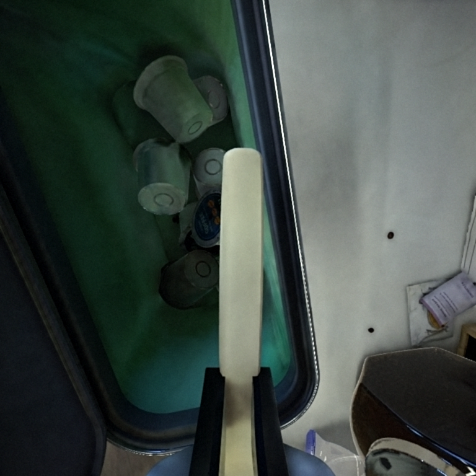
Is the used coffee pod at (154, 155) more than 2.6 cm in width? Return a boolean.
Answer:
True
What is the true length of the used coffee pod at (154, 155), not its size in pixels?
Answer:
Approximately 6.1 cm
Report the depth value at the used coffee pod at (154, 155).
Answer:
Approximately 18.5 cm
